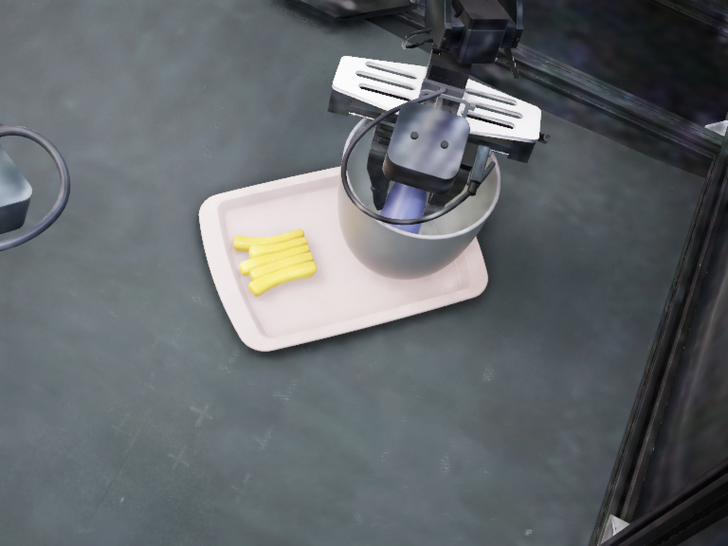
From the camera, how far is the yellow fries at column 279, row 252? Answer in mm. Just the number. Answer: 853
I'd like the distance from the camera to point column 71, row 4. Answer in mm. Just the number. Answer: 956
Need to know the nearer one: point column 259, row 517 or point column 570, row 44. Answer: point column 259, row 517
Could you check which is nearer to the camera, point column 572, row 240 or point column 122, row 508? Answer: point column 122, row 508
